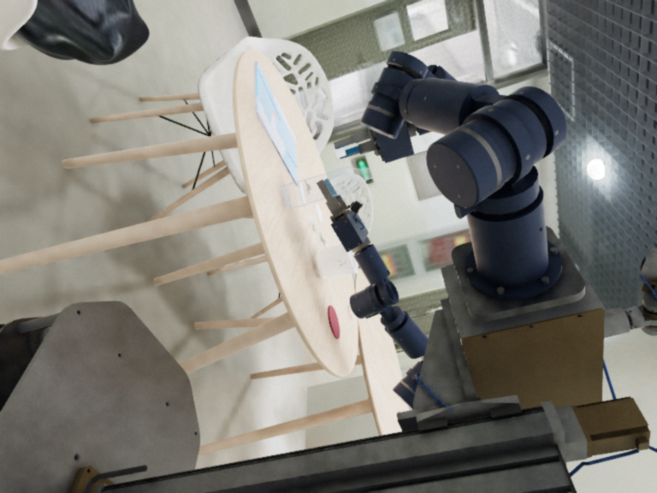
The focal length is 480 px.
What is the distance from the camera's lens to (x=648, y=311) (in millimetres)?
800

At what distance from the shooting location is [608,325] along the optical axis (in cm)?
79.2

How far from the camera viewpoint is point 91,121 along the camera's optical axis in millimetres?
1809

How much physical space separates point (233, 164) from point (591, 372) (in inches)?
57.02

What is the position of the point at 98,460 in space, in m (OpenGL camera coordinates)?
(-0.433, -0.404, -0.895)

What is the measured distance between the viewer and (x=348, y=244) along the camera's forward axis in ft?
3.527

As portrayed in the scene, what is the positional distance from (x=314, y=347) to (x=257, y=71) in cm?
70.2

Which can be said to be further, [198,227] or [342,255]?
[342,255]

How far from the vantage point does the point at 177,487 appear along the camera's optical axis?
0.768m

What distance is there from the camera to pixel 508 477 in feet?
2.116

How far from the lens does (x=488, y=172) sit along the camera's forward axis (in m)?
0.551

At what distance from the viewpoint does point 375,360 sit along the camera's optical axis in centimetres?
179.9

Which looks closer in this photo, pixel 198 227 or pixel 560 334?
pixel 560 334

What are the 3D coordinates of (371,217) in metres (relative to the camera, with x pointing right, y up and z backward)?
(0.260, 0.172, -2.858)

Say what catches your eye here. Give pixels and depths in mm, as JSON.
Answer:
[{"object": "light blue thin booklet", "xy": [271, 122], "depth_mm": 1214}, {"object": "clear water bottle", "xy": [303, 191], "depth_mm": 1123}]

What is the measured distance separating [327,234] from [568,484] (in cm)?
104.8

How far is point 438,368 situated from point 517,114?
0.419 m
